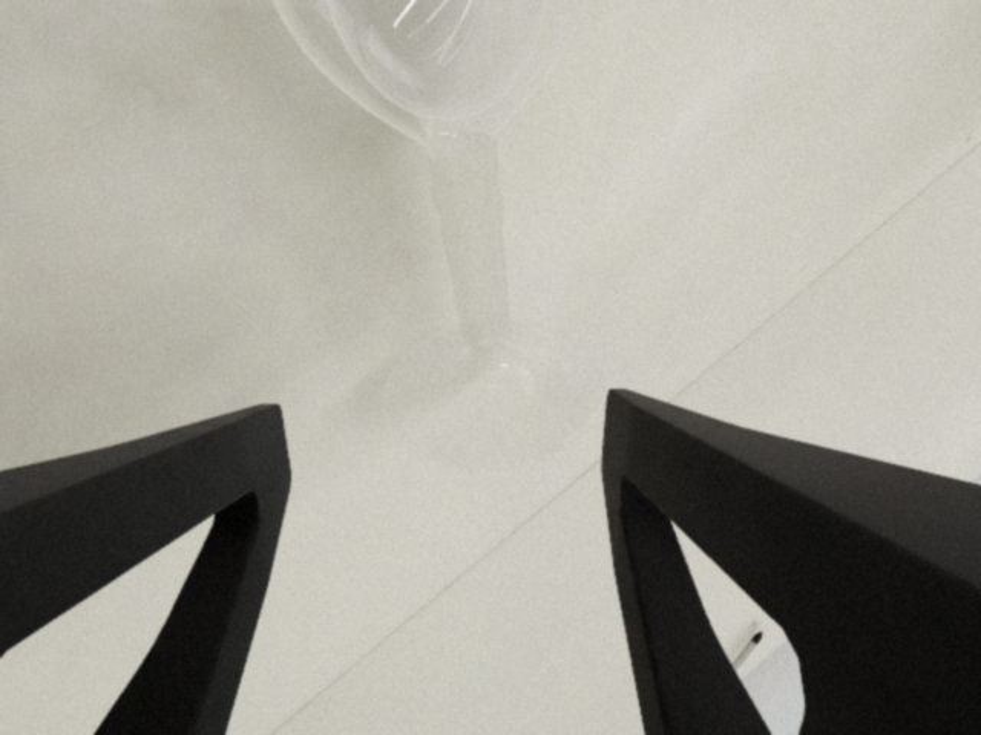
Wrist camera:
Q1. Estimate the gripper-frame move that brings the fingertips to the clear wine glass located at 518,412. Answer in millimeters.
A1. 15mm to the right, 42mm down, 81mm forward

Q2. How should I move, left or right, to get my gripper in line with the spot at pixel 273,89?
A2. left

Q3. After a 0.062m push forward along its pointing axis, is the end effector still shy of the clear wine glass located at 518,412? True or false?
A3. true

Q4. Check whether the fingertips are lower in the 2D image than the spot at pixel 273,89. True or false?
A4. true

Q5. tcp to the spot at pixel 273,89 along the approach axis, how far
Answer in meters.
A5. 0.094m

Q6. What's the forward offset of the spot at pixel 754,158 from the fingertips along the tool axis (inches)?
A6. 7.1in

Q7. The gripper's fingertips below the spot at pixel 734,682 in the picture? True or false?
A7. false

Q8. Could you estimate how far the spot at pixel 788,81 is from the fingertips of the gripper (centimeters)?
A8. 21.7cm

